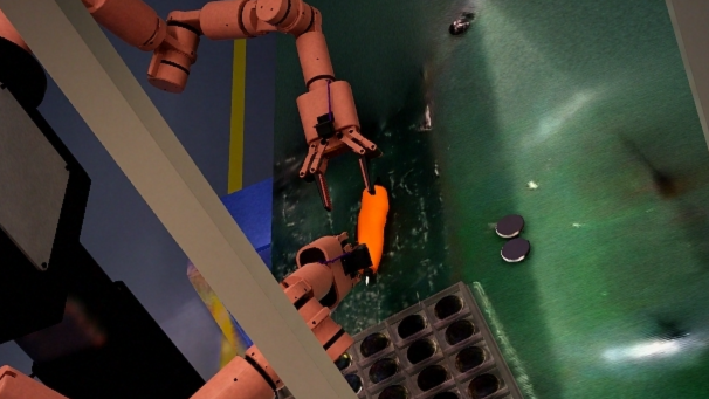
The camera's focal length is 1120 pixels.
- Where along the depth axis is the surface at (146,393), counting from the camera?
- About 1.66 m.
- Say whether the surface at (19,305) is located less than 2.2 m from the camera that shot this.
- yes
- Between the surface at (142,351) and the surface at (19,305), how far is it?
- Straight line: 0.28 m.
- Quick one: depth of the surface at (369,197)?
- It's about 1.85 m away.
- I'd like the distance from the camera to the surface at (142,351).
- The camera is 1.66 m from the surface at (142,351).
